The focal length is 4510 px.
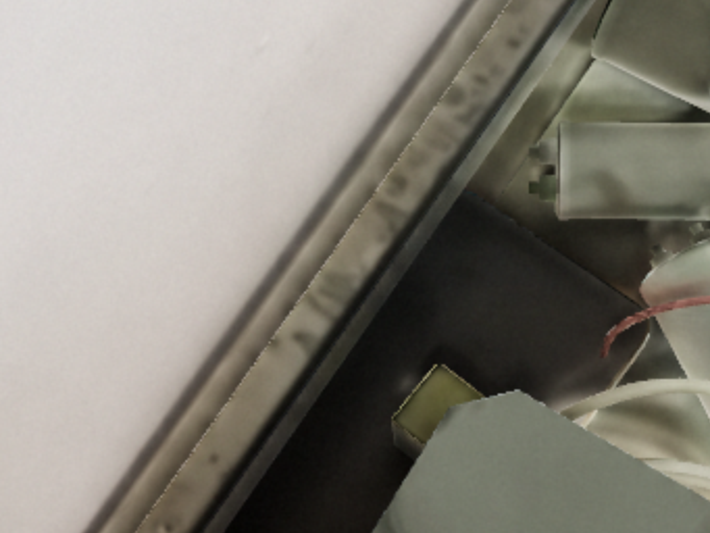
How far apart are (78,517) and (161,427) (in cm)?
4.9

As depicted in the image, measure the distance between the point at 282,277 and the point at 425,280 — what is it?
0.053 m

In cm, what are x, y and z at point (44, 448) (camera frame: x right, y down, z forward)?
(-9.0, 5.3, 130.3)

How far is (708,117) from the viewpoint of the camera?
4.942 feet

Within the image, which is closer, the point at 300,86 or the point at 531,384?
the point at 300,86

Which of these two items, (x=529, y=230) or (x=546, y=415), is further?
(x=529, y=230)

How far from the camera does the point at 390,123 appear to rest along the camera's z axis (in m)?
1.472

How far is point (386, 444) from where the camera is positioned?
1.469 m

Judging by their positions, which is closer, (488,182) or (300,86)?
(300,86)

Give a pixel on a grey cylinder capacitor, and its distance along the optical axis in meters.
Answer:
[665, 188], 1.470 meters

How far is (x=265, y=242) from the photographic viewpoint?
1.407 metres

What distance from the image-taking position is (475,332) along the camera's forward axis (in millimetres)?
1478

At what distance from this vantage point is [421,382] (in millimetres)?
1441

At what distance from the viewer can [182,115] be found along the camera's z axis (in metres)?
1.224

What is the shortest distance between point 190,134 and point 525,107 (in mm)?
295

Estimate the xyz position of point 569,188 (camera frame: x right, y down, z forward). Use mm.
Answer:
(70, -25, 1471)

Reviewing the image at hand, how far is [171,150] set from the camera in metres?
1.236

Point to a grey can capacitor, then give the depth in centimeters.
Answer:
[642, 26], 147.8 centimeters
